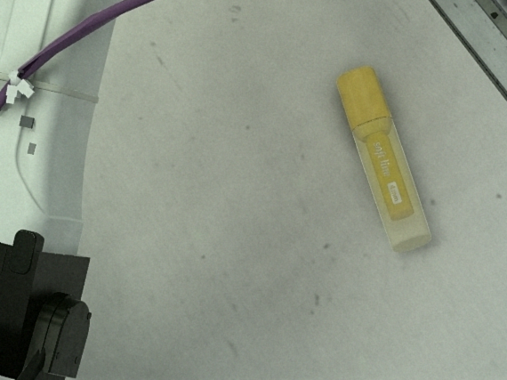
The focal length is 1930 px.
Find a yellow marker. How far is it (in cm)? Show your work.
Location: (382, 173)
Edge pixels: (371, 191), (412, 178)
Apparent span = √((412 − 371)² + (191 − 178)²) = 43 px
Real span ≈ 2.5 cm
Distance from the camera = focal length × real span / apparent span = 1930 × 2.5 / 43 = 112.2 cm
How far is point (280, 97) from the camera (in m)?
1.165
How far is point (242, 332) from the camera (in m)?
1.093
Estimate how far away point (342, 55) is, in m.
1.171
